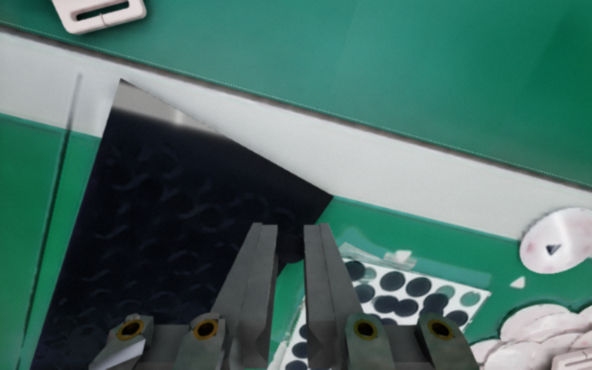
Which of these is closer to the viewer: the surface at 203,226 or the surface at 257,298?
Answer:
the surface at 257,298
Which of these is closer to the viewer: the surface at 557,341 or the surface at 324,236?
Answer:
the surface at 324,236
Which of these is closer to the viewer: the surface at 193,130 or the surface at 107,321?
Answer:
the surface at 193,130
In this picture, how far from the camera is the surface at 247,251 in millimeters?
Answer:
104mm
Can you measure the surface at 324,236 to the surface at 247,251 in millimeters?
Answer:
35mm
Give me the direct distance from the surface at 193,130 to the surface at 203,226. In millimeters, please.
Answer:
59mm
